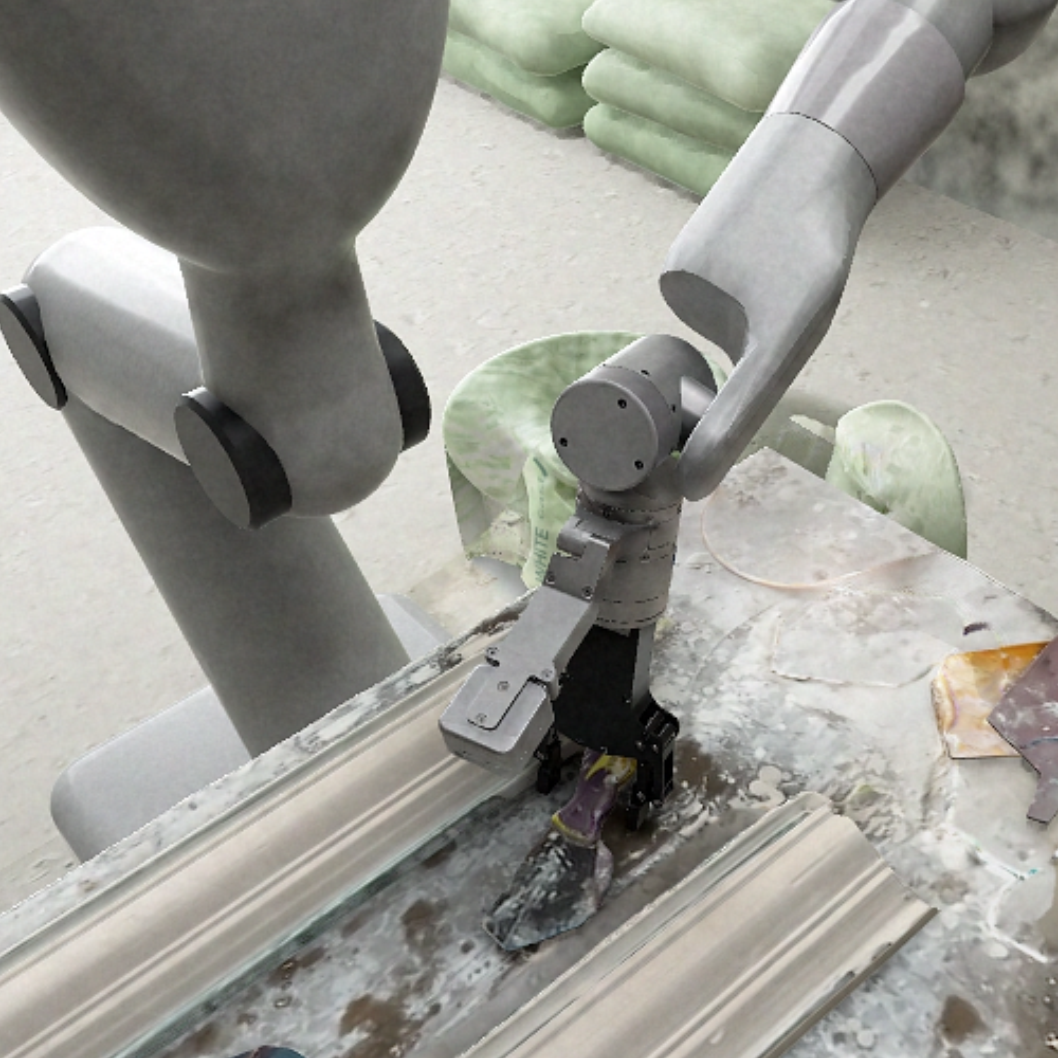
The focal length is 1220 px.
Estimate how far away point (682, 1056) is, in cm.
62.4
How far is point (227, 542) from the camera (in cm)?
106.7
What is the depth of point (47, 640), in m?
1.86
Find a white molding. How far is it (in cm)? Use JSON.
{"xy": [648, 1046], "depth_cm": 62.6}
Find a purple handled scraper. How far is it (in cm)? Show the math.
Position in the image: (553, 874)
Opposite edges: (541, 837), (611, 879)
Span in pixels = sqrt((611 - 541)^2 + (879 - 837)^2) = 82 px
Physical span: about 4.9 cm
Depth = focal length * physical span / span in pixels = 1220 * 4.9 / 82 = 72.9 cm
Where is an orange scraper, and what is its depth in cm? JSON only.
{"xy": [957, 680], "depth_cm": 83.7}
